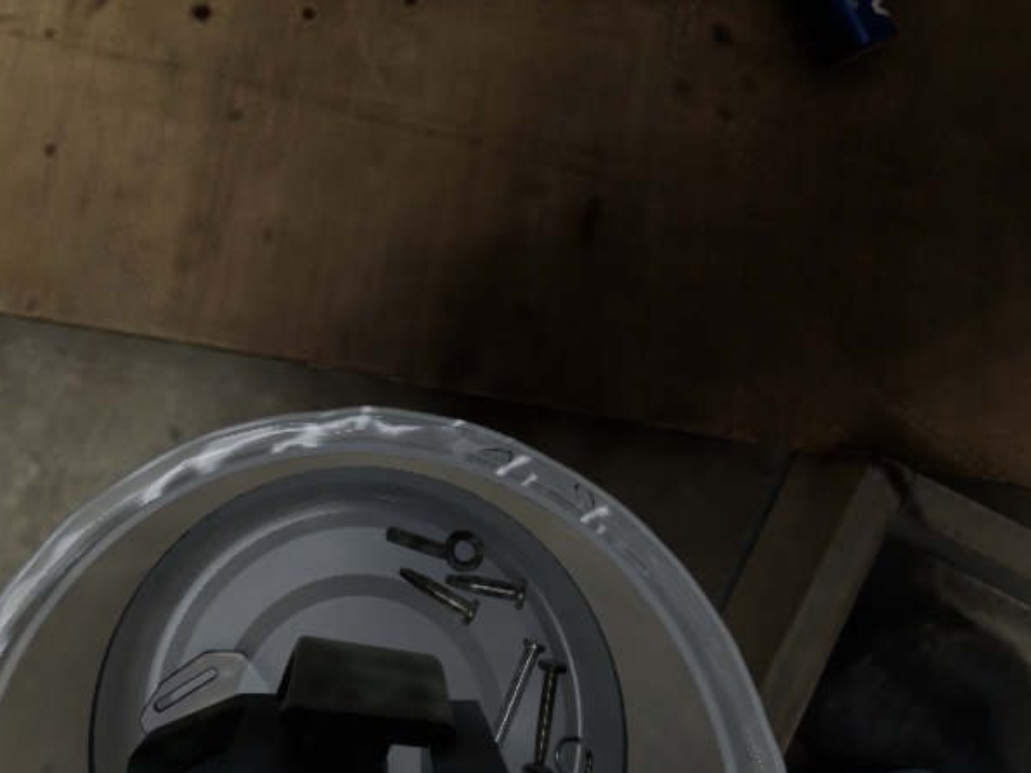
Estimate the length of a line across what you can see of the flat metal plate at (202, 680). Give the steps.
Real size ≈ 2.1 cm
Opposite edges: (145, 706), (247, 660)
Size in the image = √((247 − 145)² + (706 − 660)²) = 112 px
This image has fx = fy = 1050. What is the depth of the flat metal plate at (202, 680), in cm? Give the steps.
Distance from the camera = focal length × real size ÷ size in the image = 1050 × 2.1 ÷ 112 = 19.7 cm
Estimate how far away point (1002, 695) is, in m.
0.192
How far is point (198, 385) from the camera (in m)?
0.212
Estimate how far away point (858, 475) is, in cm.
17.2
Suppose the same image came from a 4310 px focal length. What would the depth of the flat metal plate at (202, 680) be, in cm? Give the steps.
Distance from the camera = focal length × real size ÷ size in the image = 4310 × 2.1 ÷ 112 = 80.8 cm
